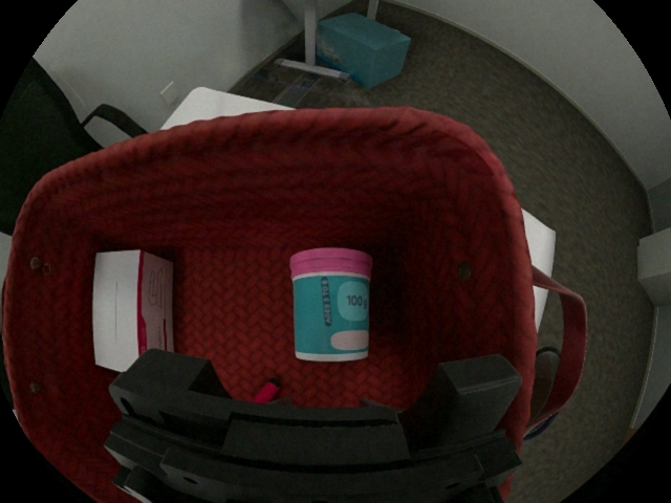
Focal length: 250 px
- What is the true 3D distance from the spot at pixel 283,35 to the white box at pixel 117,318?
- It comes to 189.5 centimetres.
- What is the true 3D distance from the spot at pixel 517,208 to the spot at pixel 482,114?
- It comes to 171.7 centimetres.
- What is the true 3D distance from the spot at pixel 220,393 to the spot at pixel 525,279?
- It comes to 12.3 centimetres.
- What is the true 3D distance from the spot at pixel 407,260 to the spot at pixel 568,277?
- It comes to 158.7 centimetres.
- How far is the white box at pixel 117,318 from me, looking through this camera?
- I'd estimate 17.1 centimetres.
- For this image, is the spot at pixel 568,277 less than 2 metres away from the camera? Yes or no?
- yes
